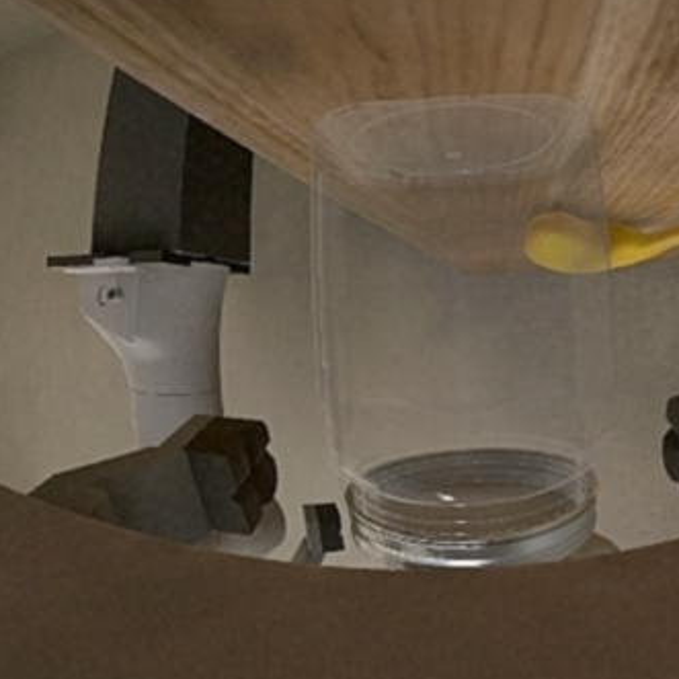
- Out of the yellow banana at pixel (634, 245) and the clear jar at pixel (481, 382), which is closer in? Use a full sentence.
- For the yellow banana at pixel (634, 245) versus the clear jar at pixel (481, 382), closer to the camera is the clear jar.
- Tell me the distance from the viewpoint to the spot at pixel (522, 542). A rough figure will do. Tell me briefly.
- The spot at pixel (522, 542) sits 12 cm from the camera.
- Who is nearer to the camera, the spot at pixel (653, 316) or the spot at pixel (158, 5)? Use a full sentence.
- Looking at the spot at pixel (653, 316) and the spot at pixel (158, 5), the camera sits closer to the spot at pixel (158, 5).
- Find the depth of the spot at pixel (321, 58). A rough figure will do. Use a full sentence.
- Seen from the camera, the spot at pixel (321, 58) lies at a depth of 9 cm.
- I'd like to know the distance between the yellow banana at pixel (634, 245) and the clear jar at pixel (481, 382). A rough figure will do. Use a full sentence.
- The Euclidean distance from the yellow banana at pixel (634, 245) to the clear jar at pixel (481, 382) measures 27 cm.
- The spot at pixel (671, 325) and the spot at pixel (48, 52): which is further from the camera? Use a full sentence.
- Of the spot at pixel (671, 325) and the spot at pixel (48, 52), the more remote from the camera is the spot at pixel (48, 52).
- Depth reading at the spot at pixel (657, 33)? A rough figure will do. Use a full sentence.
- The depth at the spot at pixel (657, 33) is 7 cm.
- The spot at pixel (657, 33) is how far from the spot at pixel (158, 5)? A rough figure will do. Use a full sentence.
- Going straight from the spot at pixel (158, 5) to the spot at pixel (657, 33) covers 10 cm.
